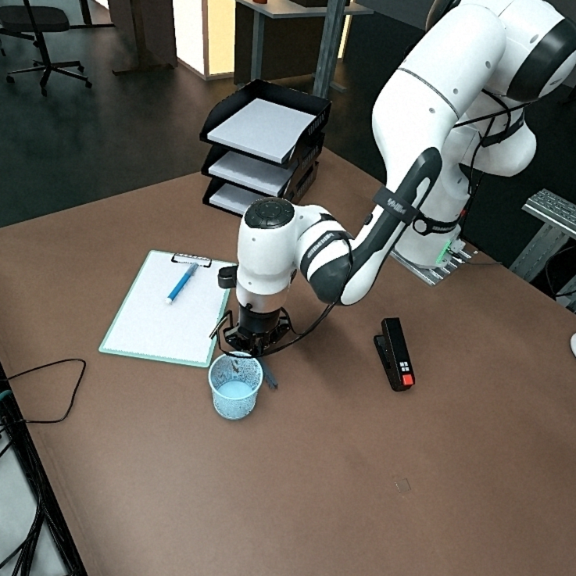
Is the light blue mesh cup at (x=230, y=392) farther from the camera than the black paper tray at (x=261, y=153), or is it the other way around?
the black paper tray
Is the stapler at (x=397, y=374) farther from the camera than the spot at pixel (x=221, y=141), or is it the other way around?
the spot at pixel (x=221, y=141)
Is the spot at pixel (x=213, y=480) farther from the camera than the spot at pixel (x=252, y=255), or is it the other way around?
the spot at pixel (x=213, y=480)
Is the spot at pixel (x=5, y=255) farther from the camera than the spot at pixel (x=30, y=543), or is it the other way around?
the spot at pixel (x=5, y=255)
